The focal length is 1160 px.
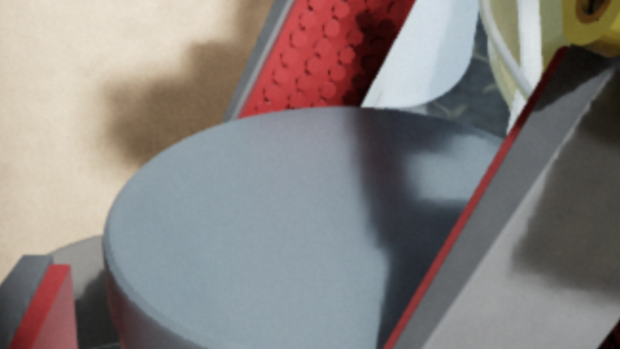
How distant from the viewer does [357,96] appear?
0.223 meters

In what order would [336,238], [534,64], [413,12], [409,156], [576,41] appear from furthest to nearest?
[413,12] → [534,64] → [409,156] → [336,238] → [576,41]

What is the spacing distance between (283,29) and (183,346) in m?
0.073

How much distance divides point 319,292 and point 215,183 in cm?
3.6

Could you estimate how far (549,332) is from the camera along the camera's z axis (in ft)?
0.475

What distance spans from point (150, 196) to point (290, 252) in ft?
0.093

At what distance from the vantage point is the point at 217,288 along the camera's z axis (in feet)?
0.555

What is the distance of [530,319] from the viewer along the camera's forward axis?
0.468 ft

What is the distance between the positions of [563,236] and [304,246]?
0.053 metres

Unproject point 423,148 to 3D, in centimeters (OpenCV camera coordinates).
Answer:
(2.0, -0.5, 20.6)

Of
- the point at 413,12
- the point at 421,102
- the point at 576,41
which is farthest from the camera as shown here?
the point at 421,102

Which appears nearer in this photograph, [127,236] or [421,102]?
[127,236]

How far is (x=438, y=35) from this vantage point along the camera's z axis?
1.019 m

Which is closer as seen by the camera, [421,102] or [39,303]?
[39,303]

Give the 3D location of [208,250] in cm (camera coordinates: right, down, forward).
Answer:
(-1.6, 1.2, 17.8)

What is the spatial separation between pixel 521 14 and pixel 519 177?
736 mm

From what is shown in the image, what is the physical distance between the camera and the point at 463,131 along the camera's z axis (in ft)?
0.694

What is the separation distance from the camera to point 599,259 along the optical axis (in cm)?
14.0

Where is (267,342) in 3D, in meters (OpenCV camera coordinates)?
(-0.006, 0.023, 0.158)

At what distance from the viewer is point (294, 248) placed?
178 mm

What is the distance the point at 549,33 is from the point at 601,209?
929mm

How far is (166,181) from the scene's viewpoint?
0.642 ft

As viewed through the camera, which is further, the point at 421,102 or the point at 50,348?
the point at 421,102
